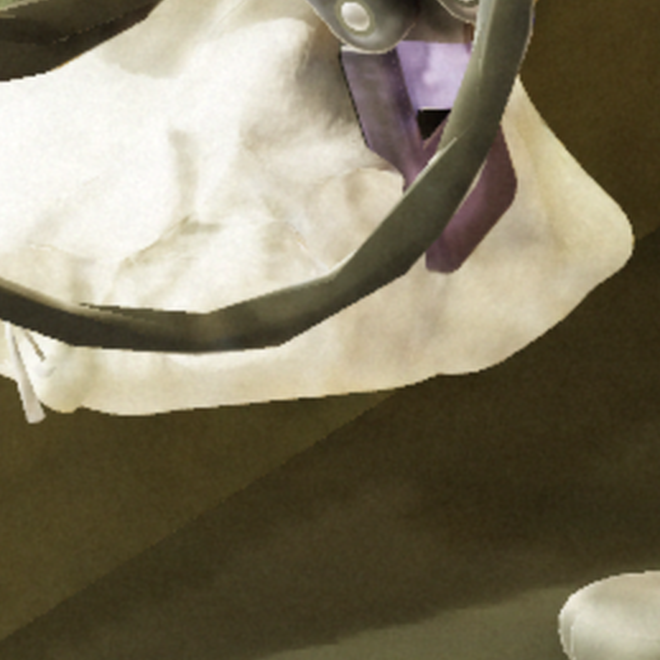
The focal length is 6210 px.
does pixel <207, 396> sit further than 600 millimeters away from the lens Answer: yes
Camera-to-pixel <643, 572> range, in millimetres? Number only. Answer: 1133
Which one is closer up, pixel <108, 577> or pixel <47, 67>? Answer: pixel <47, 67>
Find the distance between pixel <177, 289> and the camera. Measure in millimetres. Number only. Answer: 818
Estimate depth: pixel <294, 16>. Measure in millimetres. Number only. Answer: 825
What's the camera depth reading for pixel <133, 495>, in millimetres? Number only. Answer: 1165
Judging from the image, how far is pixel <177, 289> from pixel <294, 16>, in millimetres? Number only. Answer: 40
